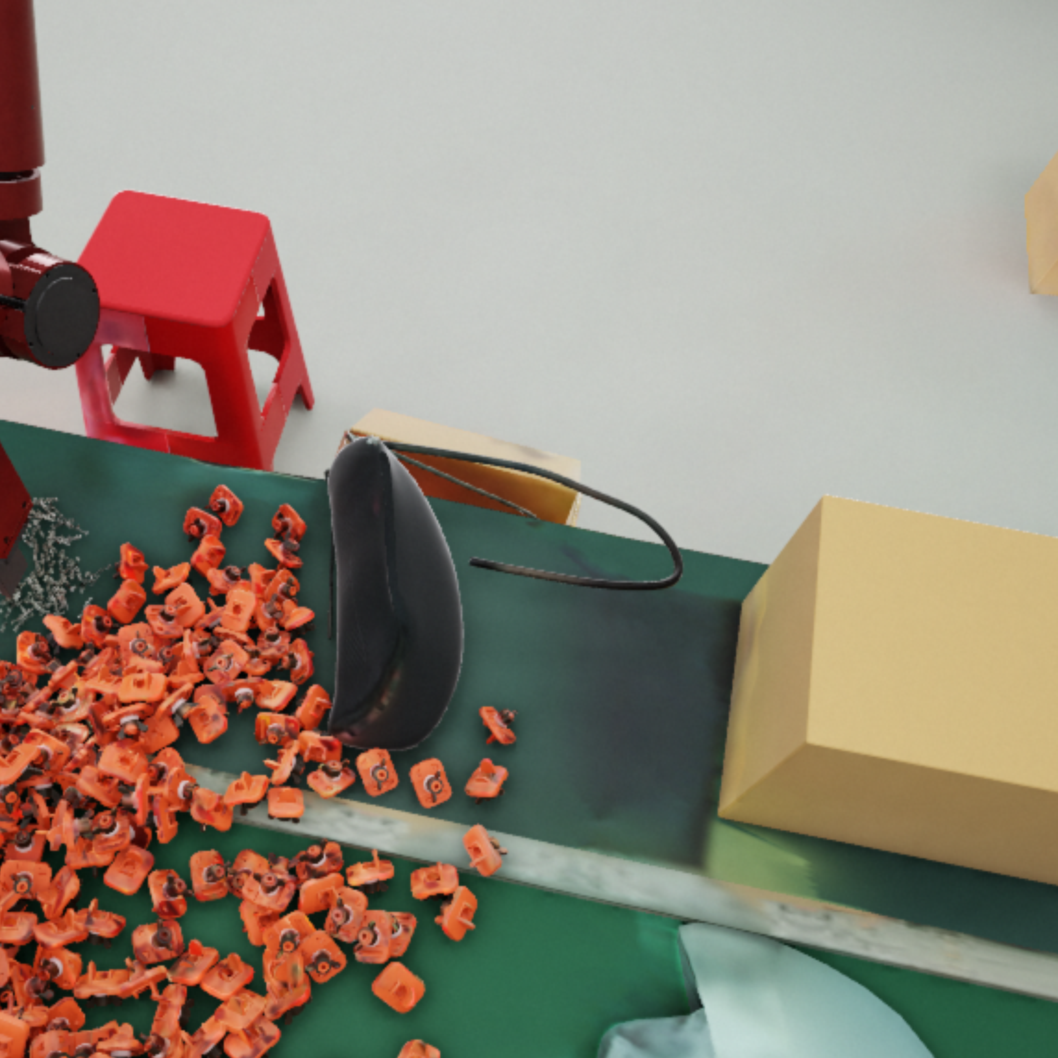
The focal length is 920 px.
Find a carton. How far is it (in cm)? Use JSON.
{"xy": [997, 711], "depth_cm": 61.7}
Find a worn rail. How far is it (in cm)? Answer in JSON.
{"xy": [1005, 959], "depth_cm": 70.1}
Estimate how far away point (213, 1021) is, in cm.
64.1
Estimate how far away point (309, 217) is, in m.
2.20
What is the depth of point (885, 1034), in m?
0.66
